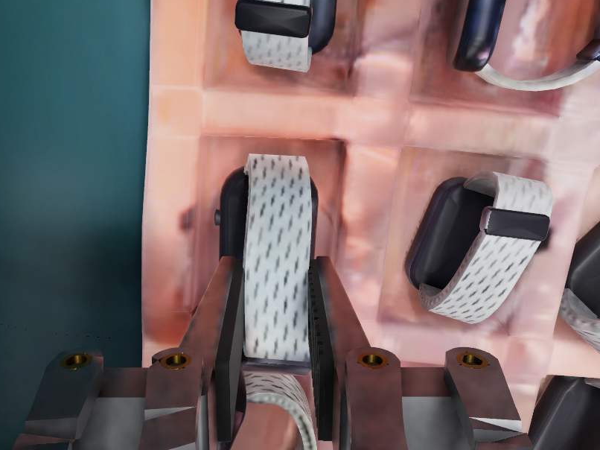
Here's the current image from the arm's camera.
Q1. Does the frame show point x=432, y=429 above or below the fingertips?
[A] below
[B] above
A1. A

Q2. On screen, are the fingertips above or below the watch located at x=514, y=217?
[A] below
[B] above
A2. A

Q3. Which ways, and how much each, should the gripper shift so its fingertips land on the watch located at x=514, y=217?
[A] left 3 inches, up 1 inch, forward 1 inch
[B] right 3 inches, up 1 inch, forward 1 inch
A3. B

